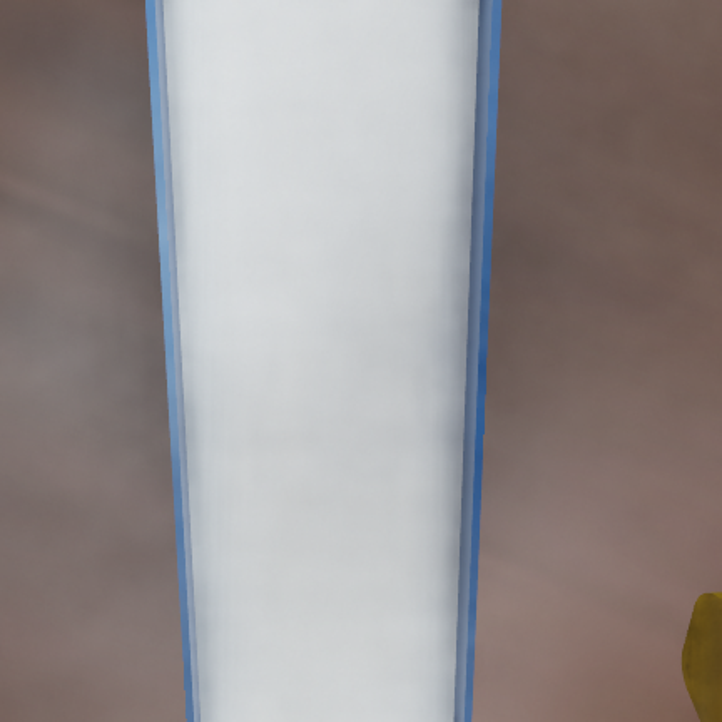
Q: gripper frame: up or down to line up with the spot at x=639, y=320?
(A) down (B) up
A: A
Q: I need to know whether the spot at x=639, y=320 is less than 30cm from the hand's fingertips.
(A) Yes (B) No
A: A
